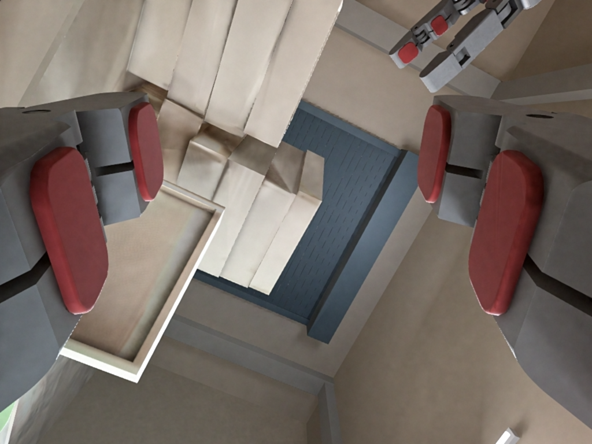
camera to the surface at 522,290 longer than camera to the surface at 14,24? No
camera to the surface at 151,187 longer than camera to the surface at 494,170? Yes
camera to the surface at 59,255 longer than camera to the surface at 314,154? No
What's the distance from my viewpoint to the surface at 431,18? Looking through the camera, the surface at 431,18 is about 23.5 inches away.
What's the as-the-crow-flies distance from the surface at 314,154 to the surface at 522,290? From the surface at 314,154 to the surface at 522,290 it is 25.4 inches.
